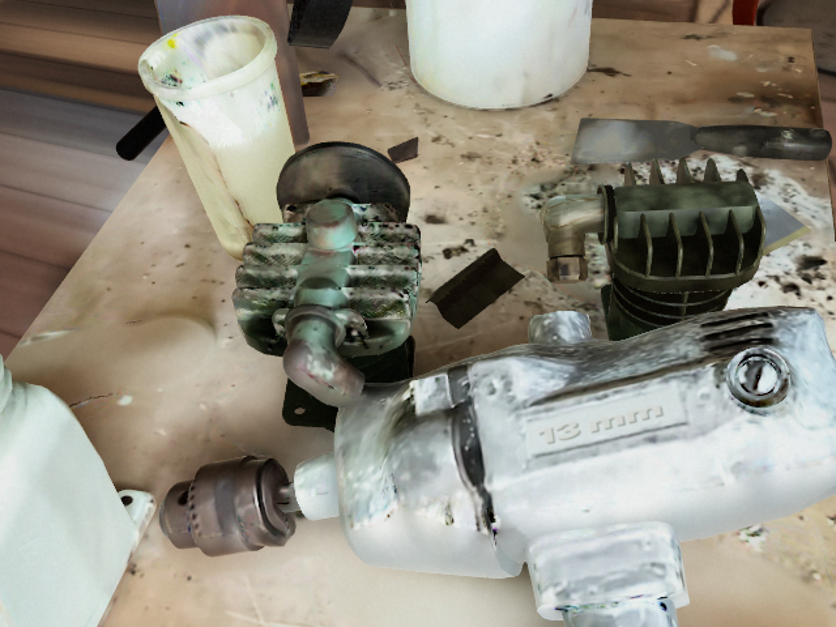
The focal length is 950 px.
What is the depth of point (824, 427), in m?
0.423
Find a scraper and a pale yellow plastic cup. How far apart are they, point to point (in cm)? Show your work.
Scraper: at (687, 140), depth ≈ 82.0 cm
Pale yellow plastic cup: at (244, 109), depth ≈ 64.8 cm
Offset across the image ≈ 35.2 cm
Depth offset = 82.0 - 64.8 = 17.2 cm
Total distance = √(offset across the image² + depth offset²) = √(35.2² + 17.2²) = 39.2 cm
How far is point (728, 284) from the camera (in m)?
0.564
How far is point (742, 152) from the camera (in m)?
0.801
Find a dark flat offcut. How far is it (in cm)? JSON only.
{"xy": [408, 153], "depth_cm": 83.6}
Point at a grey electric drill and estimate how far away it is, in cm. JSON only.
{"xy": [545, 435], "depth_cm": 44.5}
